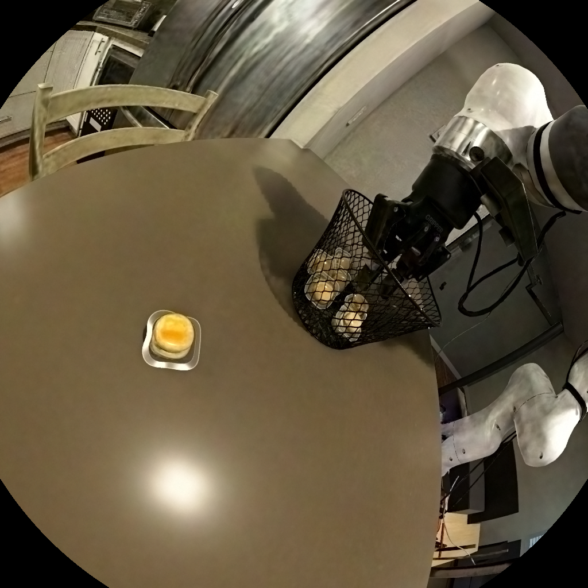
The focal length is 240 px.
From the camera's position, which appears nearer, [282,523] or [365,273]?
[282,523]

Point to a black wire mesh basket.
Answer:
(430, 325)

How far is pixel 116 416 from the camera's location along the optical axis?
0.321ft

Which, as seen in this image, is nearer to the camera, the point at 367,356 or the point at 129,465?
the point at 129,465

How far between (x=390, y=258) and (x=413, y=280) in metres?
0.532

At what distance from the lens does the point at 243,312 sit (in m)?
0.204

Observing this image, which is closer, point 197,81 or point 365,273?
point 365,273

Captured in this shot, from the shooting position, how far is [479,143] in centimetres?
14.5

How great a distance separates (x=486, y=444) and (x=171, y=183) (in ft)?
2.247

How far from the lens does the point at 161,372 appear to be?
0.132 meters

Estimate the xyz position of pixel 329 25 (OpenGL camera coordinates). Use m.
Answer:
(0.112, 0.839, -0.397)

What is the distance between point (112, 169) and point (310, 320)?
275 millimetres

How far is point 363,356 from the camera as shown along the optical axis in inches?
11.26

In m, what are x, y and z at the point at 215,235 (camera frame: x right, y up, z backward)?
(-0.080, 0.060, -0.232)

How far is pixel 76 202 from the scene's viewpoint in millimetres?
136

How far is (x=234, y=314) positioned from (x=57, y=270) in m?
0.149

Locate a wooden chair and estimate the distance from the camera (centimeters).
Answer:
[154,135], 42.0 centimeters

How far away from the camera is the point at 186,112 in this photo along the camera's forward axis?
2.199 ft

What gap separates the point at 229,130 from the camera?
2.285 feet
